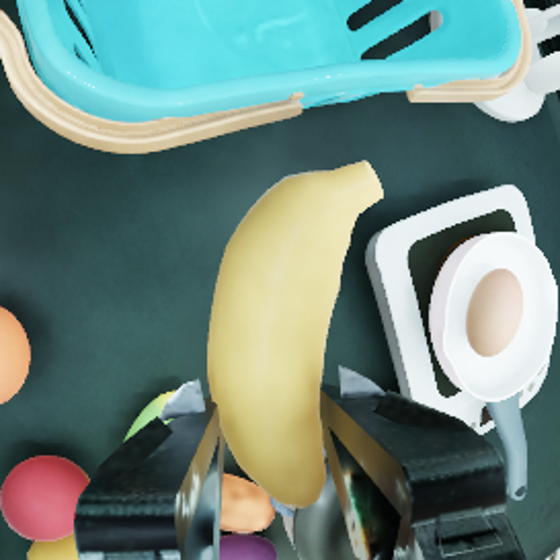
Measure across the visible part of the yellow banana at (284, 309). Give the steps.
Real size ≈ 8.2 cm
Edge pixels: (251, 477), (313, 172)
Apparent size = √((313 − 251)² + (477 − 172)²) = 311 px
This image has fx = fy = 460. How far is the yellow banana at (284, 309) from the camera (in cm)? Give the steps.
Depth = focal length × real size / apparent size = 460 × 8.2 / 311 = 12.1 cm
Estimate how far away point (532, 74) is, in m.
0.273
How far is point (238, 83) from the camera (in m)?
0.143
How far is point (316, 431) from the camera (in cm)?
12.4
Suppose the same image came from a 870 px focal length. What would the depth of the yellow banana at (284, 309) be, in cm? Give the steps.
Depth = focal length × real size / apparent size = 870 × 8.2 / 311 = 22.9 cm
